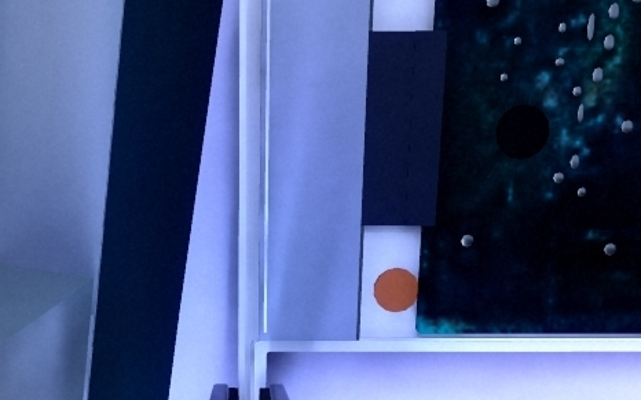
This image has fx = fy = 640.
the depth at the point at (x=273, y=147), in cm? Roughly is fine. Leave out the unit.

17

In three-dimensional space, how far apart are the point at (x=466, y=11) and the point at (x=253, y=334), in cm? Roughly is fine. Leave out the unit.

10

Give me the depth of the point at (x=450, y=329). I need it in cm. Roughly is fine. Leave out the unit.

19

Report the depth value at the point at (x=281, y=259). I need it in cm. Roughly is fine. Leave out the unit.

18

distance from camera to the point at (x=378, y=35), in cm? Roughly is fine. Leave out the unit.

18

Camera-to-point at (x=466, y=11) range, in cm? Roughly is fine. Leave out the unit.

18

Tell me the distance from the camera to the point at (x=363, y=154). I need it in cm. Roughly is fine. Leave out the unit.

18

How far does the camera sit from the point at (x=253, y=334), in cm? Roughly is fine. Leave out the unit.

18

